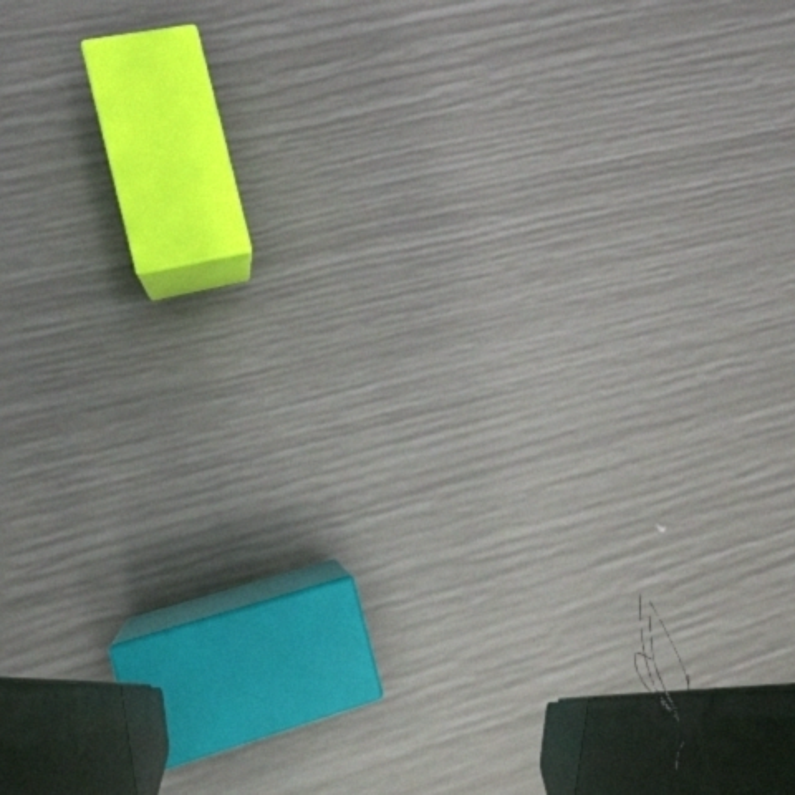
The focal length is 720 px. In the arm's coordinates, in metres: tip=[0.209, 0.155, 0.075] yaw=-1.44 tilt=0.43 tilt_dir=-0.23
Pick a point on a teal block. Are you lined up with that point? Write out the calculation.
Teal block: pixel (295, 618)
Going straight down, the gripper lands at: (308, 610)
Gap right in the picture ~ -0.002 m
Gap up in the picture ~ -0.002 m
Picture right, in the arm's axes = (cos(yaw), sin(yaw)) = (cos(-1.44), sin(-1.44)) = (0.130, -0.991)
Picture up, in the arm's axes = (-sin(yaw), cos(yaw)) = (0.991, 0.130)
Move = gap right * picture right + gap up * picture up = -0.002 * (0.130, -0.991) + (-0.002) * (0.991, 0.130) = (-0.002, 0.002) m
Target = tip + move = (0.209, 0.155) + (-0.002, 0.002) = (0.207, 0.157) m
Distance to move = sqrt((-0.002)**2 + 0.002**2) = 0.003 m
Lined up (within 0.02 m)? 0.003 < 0.02, so yes
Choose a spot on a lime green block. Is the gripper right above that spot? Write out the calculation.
Lime green block: pixel (187, 242)
Going straight down, the gripper lands at: (308, 610)
Gap right in the picture ~ -0.025 m
Gap up in the picture ~ 0.075 m
Picture right, in the arm's axes = (cos(yaw), sin(yaw)) = (cos(-1.44), sin(-1.44)) = (0.130, -0.991)
Picture up, in the arm's axes = (-sin(yaw), cos(yaw)) = (0.991, 0.130)
Move = gap right * picture right + gap up * picture up = -0.025 * (0.130, -0.991) + 0.075 * (0.991, 0.130) = (0.071, 0.035) m
Target = tip + move = (0.209, 0.155) + (0.071, 0.035) = (0.280, 0.190) m
Distance to move = sqrt(0.071**2 + 0.035**2) = 0.079 m
Lined up (within 0.02 m)? 0.079 >= 0.02, so no
